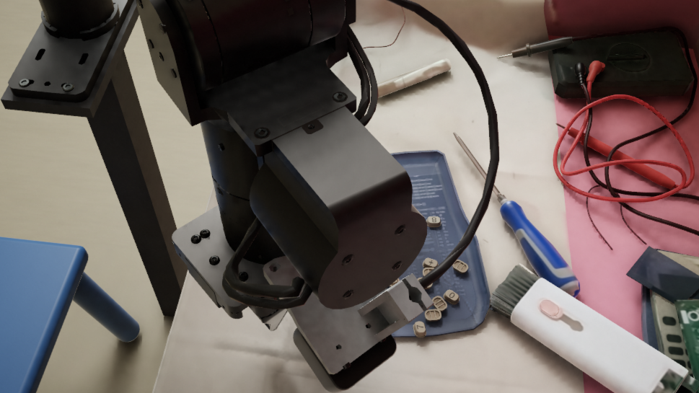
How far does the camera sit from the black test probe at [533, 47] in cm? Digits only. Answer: 66.7
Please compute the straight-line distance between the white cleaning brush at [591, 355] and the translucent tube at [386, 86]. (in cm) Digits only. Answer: 29.0
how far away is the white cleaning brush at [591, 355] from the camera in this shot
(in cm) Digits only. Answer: 47.8
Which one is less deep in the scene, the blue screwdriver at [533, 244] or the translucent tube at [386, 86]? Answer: blue screwdriver
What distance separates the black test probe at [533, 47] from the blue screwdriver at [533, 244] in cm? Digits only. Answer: 21.6
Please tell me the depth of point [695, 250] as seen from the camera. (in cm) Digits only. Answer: 56.1
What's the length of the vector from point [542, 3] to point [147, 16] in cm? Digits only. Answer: 46.8
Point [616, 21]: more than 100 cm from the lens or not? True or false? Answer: false
